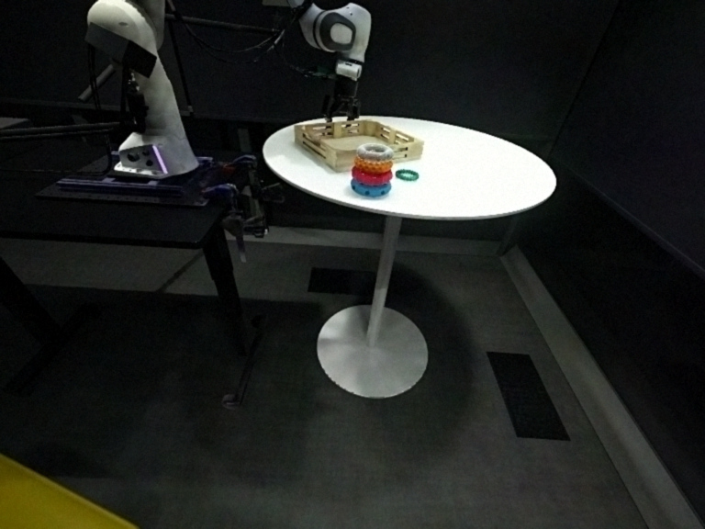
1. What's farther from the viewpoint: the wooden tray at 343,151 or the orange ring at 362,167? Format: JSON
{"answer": "wooden tray"}
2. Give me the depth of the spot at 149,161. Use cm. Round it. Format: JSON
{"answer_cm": 86}
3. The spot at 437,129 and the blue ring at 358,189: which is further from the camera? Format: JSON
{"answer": "spot at 437,129"}
